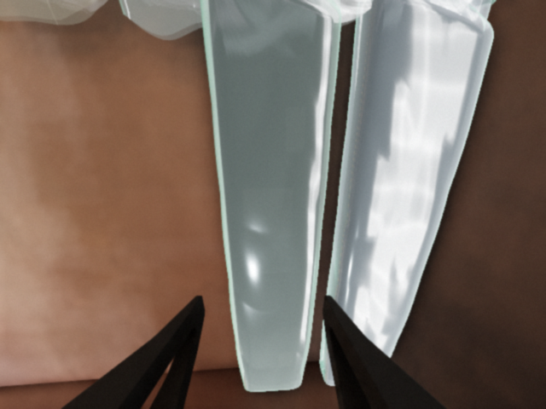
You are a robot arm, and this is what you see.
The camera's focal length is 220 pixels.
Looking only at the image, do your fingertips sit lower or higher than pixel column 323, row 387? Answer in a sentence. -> In the image, the fingertips appear higher than pixel column 323, row 387.
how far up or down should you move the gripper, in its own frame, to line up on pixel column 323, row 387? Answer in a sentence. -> In the tool frame, pixel column 323, row 387's up/down displacement from the approach line is 12.3 cm down.
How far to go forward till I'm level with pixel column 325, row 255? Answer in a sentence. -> The gripper's remaining advance to be level with pixel column 325, row 255 is 4.3 cm.
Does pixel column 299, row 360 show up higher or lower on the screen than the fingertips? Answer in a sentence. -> Pixel column 299, row 360 is lower in the picture.
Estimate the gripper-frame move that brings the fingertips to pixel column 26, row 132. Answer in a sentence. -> From the current fingertip position, pixel column 26, row 132 is reached by moving 12.7 cm left, 8.6 cm up and 3.7 cm forward.
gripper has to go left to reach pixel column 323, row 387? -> No
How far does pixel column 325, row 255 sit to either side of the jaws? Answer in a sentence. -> Seen from the wrist camera, pixel column 325, row 255 is offset from the fingertips by 4.4 cm right.
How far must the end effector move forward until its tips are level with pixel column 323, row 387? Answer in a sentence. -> The approach depth from the fingertips to pixel column 323, row 387 is about 1.4 cm.
